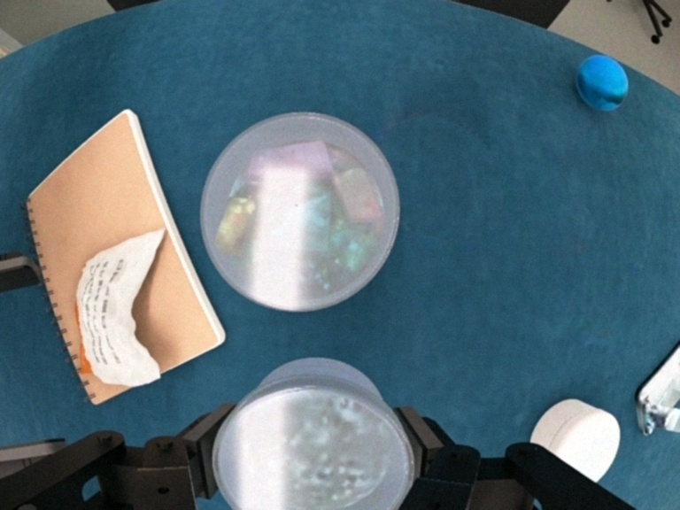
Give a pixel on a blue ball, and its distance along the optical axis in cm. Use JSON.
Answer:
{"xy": [606, 94], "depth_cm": 19.9}

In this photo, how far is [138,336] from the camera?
21.4 centimetres

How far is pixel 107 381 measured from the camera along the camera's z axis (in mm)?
189

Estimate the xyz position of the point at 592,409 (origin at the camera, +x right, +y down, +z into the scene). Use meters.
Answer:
(0.193, 0.118, 0.188)

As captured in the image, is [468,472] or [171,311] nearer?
[468,472]

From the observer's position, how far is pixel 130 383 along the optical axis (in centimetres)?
18.6

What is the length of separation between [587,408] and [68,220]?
0.45m

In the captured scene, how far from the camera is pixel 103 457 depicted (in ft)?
0.20

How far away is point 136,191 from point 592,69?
38.4 cm

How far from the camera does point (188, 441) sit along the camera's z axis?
0.268ft

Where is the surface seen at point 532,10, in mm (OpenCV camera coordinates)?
(258, -327, 316)

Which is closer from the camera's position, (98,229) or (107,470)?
(107,470)

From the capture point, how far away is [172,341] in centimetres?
21.4

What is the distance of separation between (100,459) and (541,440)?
0.28m

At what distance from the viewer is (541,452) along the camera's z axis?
0.221 feet

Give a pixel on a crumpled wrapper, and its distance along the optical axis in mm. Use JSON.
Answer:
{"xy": [116, 274], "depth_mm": 199}

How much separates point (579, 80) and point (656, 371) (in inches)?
11.41

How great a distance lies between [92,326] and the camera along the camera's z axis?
17.9 cm

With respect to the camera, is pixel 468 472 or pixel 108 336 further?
pixel 108 336
